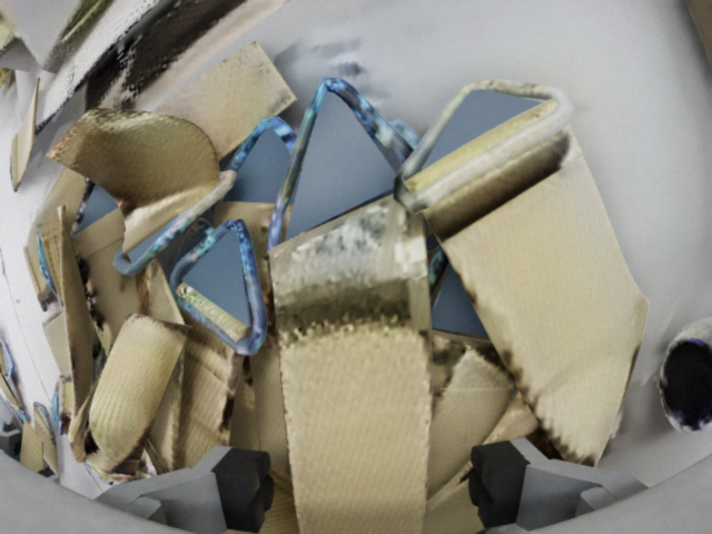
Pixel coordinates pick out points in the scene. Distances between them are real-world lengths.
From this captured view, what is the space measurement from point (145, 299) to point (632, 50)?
0.190 m

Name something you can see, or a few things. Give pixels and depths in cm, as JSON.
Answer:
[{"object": "tan strap", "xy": [364, 402], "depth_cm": 7.9}]

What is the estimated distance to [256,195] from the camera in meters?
0.100

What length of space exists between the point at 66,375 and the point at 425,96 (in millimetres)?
270

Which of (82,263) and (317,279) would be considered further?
(82,263)

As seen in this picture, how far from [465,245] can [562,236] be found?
0.078 ft

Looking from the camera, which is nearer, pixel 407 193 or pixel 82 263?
pixel 407 193

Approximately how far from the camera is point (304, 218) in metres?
0.084

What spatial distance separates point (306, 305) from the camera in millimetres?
82

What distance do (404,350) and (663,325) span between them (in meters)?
0.094

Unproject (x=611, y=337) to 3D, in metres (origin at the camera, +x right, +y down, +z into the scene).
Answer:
(0.071, 0.020, 0.075)

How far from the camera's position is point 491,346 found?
0.271ft

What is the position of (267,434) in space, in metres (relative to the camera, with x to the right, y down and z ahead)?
(-0.030, 0.057, 0.103)

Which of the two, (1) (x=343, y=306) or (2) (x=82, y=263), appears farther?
(2) (x=82, y=263)

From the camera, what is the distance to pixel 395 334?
7.8 cm

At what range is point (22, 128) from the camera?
137mm

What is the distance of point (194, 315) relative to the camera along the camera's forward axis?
90 millimetres

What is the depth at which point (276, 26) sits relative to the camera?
0.098 metres
